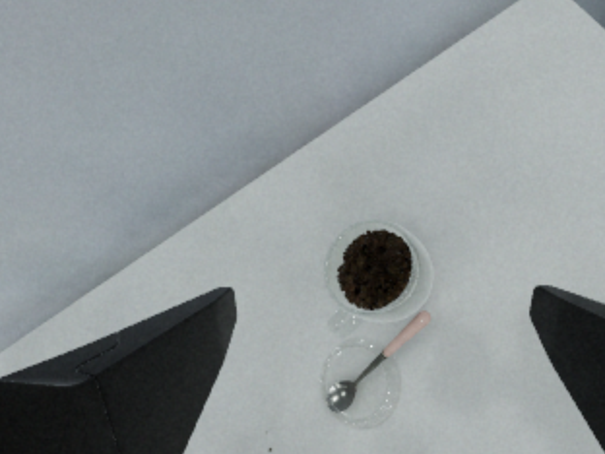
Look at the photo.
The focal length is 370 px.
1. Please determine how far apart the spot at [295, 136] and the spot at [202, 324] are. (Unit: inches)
approx. 18.2 in
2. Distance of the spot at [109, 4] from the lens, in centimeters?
approx. 35.3 cm
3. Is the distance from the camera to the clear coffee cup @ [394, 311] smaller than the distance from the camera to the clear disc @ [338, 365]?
yes
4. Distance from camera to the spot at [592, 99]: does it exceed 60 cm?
no
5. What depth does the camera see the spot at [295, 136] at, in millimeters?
approx. 529 mm
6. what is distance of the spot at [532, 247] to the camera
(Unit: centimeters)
approx. 32.4 cm
